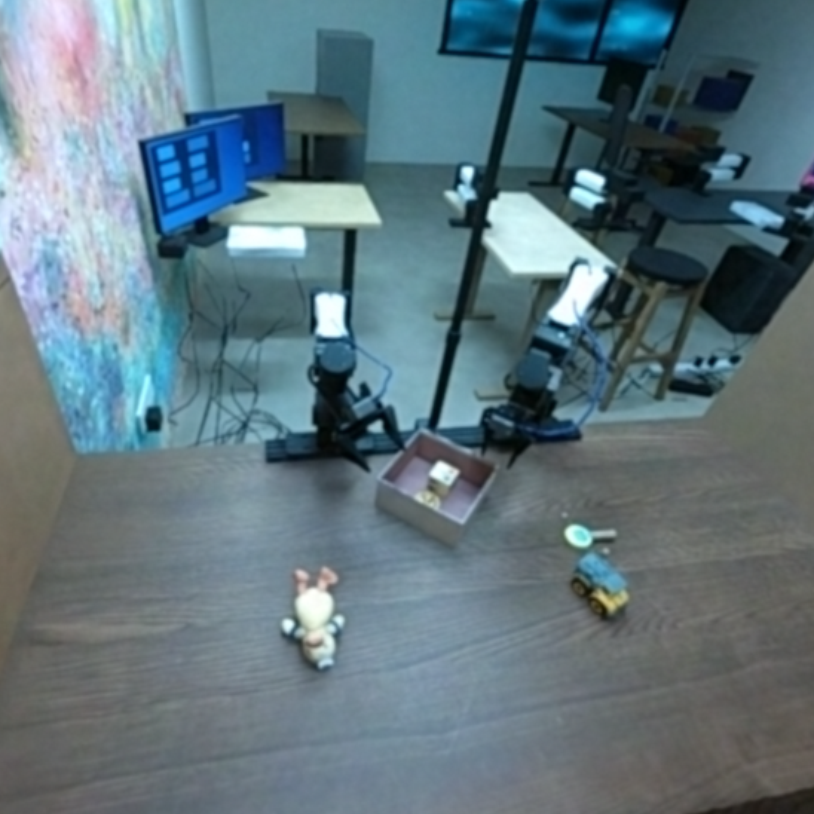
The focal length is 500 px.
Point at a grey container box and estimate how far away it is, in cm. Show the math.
Pixel: (392, 493)
Opposite edges: (392, 461), (477, 509)
Span in pixels = sqrt((477 - 392)^2 + (509 - 461)^2) = 98 px
Physical span ≈ 20.0 cm
Depth = focal length * physical span / span in pixels = 500 * 20.0 / 98 = 102.0 cm
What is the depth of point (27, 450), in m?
0.887
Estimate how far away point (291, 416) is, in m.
2.397
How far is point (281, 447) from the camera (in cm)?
116.1
